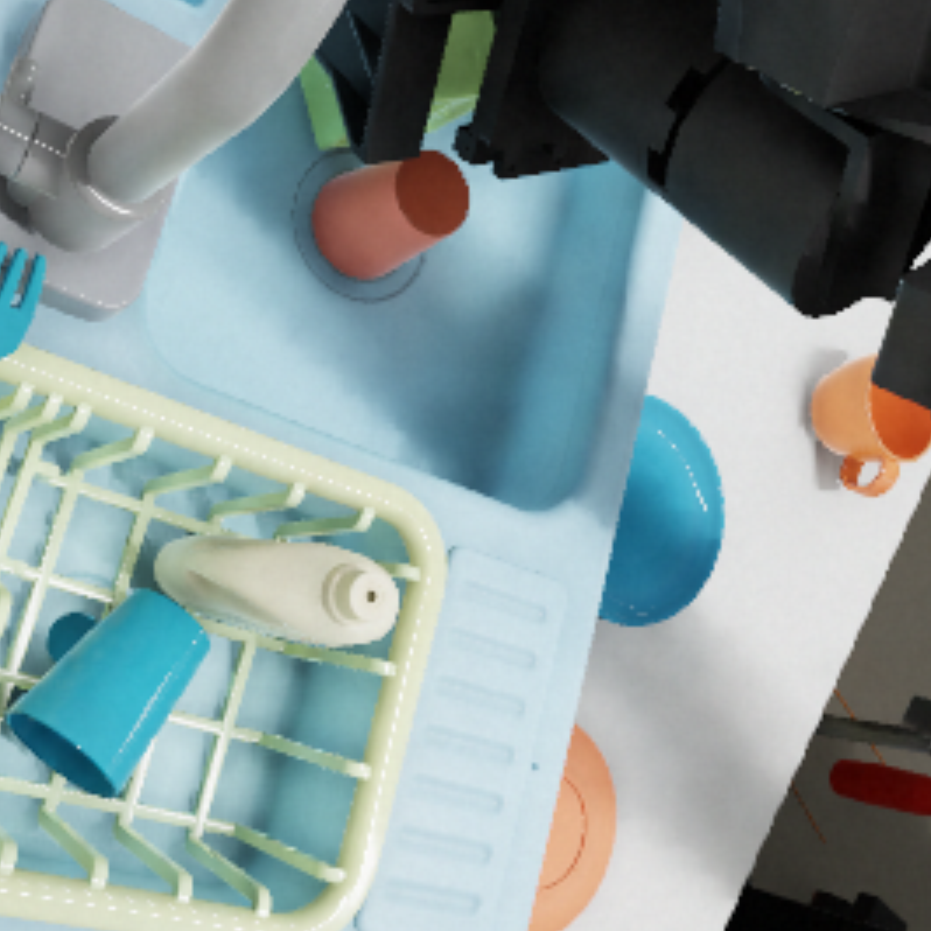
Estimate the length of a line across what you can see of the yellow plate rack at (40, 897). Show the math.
True size ≈ 14.0 cm
Edge pixels: (0, 916), (193, 409)
Apparent size = √((193 - 0)² + (916 - 409)²) = 542 px
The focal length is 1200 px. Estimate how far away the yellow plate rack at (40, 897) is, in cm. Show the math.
Depth = focal length · true size / apparent size = 1200 · 14.0 / 542 = 31.0 cm
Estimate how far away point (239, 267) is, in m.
0.429
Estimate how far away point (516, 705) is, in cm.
40.1
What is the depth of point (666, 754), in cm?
56.6
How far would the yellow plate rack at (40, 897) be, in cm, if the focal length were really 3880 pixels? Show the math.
Depth = focal length · true size / apparent size = 3880 · 14.0 / 542 = 100.2 cm
